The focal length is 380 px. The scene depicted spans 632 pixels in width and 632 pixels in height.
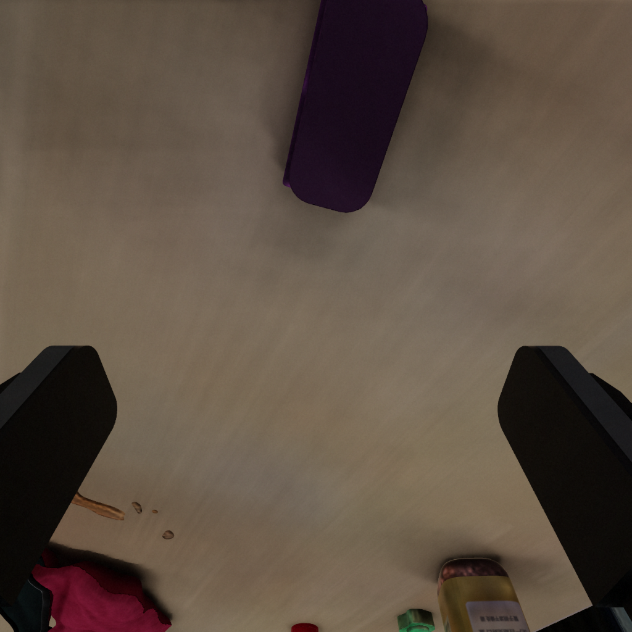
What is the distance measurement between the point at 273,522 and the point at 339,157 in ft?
0.92

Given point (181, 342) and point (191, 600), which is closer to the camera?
point (181, 342)

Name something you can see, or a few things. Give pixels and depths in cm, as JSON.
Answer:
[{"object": "brown strip", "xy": [107, 509], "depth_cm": 28.7}]

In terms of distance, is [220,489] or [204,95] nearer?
[204,95]

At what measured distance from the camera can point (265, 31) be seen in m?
0.13

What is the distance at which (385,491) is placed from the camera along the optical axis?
27.5 centimetres

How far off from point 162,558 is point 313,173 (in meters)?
0.35

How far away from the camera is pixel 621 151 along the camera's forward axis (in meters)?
0.15

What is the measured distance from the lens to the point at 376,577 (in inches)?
13.69

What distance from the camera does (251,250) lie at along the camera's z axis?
17.4 centimetres

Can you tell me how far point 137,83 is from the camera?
0.14m

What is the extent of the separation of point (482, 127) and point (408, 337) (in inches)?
3.98

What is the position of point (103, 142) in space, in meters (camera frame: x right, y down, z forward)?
(-0.083, -0.068, 0.149)

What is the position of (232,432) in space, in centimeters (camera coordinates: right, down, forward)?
(-5.3, 7.4, 24.1)

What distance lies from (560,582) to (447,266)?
361 millimetres

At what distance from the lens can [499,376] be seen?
215 millimetres

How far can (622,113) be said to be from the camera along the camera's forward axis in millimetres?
143

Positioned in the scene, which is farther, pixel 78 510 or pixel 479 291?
pixel 78 510
